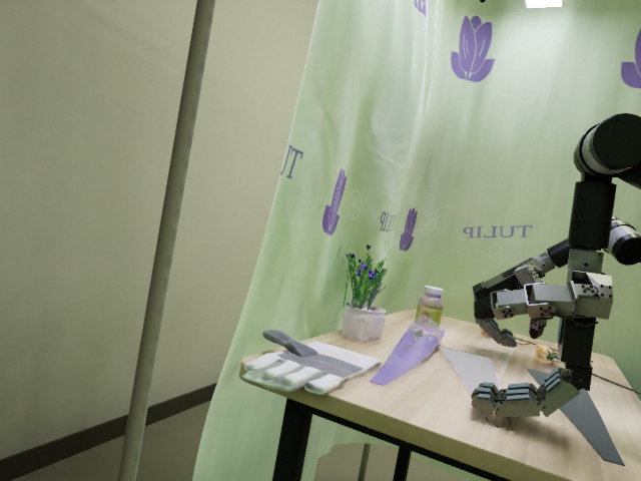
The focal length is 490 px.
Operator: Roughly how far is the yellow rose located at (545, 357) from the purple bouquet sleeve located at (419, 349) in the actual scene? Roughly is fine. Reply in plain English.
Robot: distance from the yellow rose located at (545, 357) to the purple bouquet sleeve located at (419, 349) is roughly 0.4m
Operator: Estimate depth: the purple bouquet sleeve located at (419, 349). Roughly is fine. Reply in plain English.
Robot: The camera's distance to the purple bouquet sleeve located at (419, 349) comes out to 1.0m.
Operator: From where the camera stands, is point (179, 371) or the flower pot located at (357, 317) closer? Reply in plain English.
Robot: Of point (179, 371) and the flower pot located at (357, 317), nearest the camera position is the flower pot located at (357, 317).
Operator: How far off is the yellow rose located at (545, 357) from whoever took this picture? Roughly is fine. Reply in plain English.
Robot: From the lens, the yellow rose located at (545, 357) is about 1.1m away.
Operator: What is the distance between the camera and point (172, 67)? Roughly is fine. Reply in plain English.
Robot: The camera's distance to point (172, 67) comes out to 1.9m.
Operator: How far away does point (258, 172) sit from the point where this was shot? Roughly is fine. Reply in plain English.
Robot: From where the picture was taken, point (258, 172) is about 2.5m away.
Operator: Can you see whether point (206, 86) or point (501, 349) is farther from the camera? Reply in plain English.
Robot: Between point (206, 86) and point (501, 349), the one lying at greater depth is point (206, 86).
